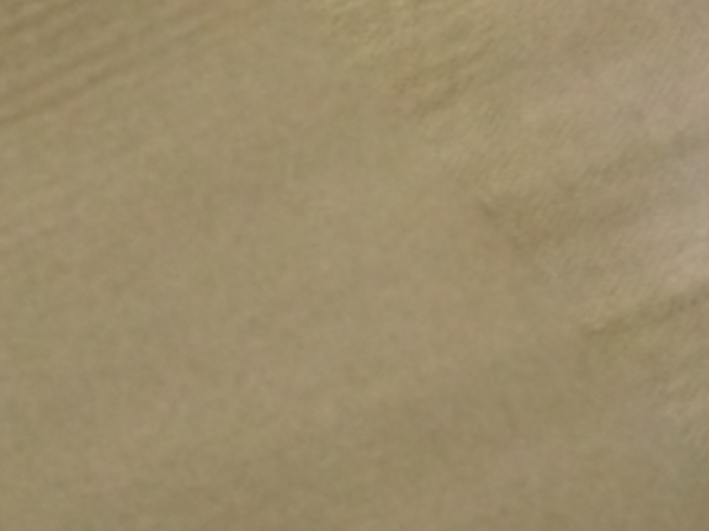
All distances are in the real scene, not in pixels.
How far is the spot at (83, 372) from the spot at (488, 500)? Answer in a sentence.
The real-world distance between the spot at (83, 372) and the spot at (488, 500) is approximately 74 mm.
How far into the scene is the spot at (83, 372), counting from the camera? Answer in a sentence.
The camera depth at the spot at (83, 372) is 625 mm.
What's the 3D distance the spot at (31, 383) to the spot at (102, 372)? Answer in a sentence.
The direct distance between the spot at (31, 383) and the spot at (102, 372) works out to 13 mm.
i need the depth for the spot at (31, 383)
Answer in a sentence.
The photo places the spot at (31, 383) at a depth of 627 mm.
Guess how far the spot at (263, 82) is from the lens. Answer in a sentence.
The camera is separated from the spot at (263, 82) by 625 mm.
What's the distance to the spot at (472, 23) from the camera position? Answer in a sentence.
The camera's distance to the spot at (472, 23) comes out to 619 mm.
